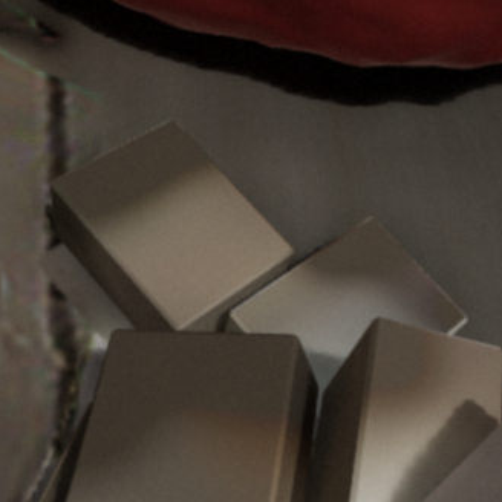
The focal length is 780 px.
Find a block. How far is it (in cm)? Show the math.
Location: (201, 432)
Edge pixels: (76, 459), (305, 488)
Size in the image = sqrt((305 - 76)**2 + (488 - 459)**2) = 231 px
True size ~ 3.0 cm
Distance from the camera = focal length * true size / size in the image = 780 * 3.0 / 231 = 10.1 cm
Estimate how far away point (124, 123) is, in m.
0.17
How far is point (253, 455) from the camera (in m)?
0.10
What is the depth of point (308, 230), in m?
0.17
